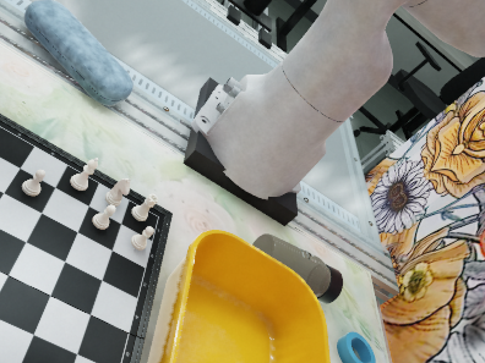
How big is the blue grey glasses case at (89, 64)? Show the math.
Actual span ≈ 16.1 cm
Opposite edges: (31, 2), (124, 100)
Apparent span = sqrt((124 - 31)^2 + (100 - 2)^2) = 135 px
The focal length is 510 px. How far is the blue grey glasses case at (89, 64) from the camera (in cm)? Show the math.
Distance = focal length * actual span / apparent span = 510 * 16.1 / 135 = 60.8 cm
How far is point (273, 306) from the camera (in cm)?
54.1
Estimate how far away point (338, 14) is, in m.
0.549
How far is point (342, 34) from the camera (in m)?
0.550
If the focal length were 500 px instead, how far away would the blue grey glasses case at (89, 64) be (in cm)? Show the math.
Distance = focal length * actual span / apparent span = 500 * 16.1 / 135 = 59.6 cm
